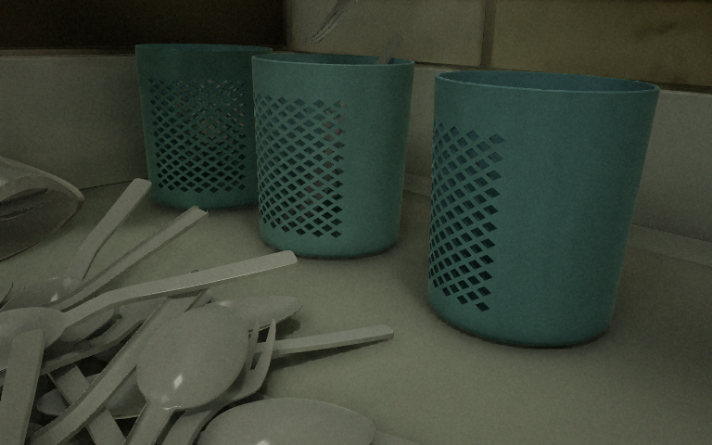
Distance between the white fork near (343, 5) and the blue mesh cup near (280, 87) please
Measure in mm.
73
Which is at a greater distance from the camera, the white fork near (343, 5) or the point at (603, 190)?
white fork near (343, 5)
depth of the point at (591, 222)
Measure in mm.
254
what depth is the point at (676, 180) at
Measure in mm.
387
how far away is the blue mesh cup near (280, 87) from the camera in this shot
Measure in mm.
337
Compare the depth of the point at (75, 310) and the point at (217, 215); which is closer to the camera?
point at (75, 310)
